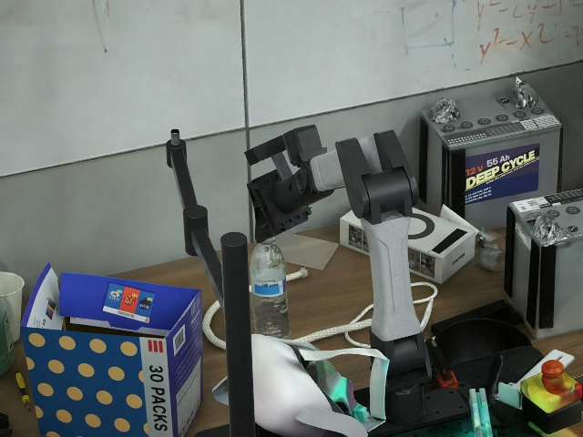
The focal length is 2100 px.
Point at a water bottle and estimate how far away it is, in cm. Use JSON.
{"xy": [265, 261], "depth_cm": 359.1}
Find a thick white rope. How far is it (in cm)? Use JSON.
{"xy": [336, 330], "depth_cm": 369.0}
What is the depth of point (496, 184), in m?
3.929
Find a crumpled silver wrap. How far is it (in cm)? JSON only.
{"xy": [447, 109], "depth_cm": 390.9}
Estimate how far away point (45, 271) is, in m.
3.497
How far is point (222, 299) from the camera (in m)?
2.576
